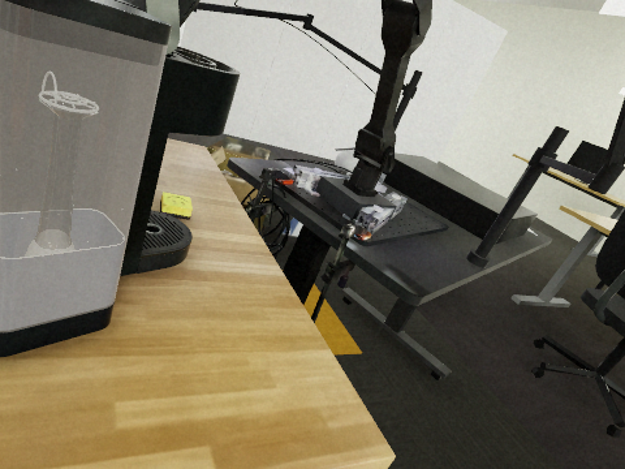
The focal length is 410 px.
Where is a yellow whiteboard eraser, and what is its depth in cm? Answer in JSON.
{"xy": [177, 210], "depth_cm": 70.3}
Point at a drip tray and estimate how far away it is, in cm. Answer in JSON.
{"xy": [150, 265], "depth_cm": 54.3}
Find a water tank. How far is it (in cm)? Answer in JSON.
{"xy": [38, 197], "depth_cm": 30.9}
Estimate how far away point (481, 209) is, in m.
1.214
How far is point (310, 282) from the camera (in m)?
1.029
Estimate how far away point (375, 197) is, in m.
0.990
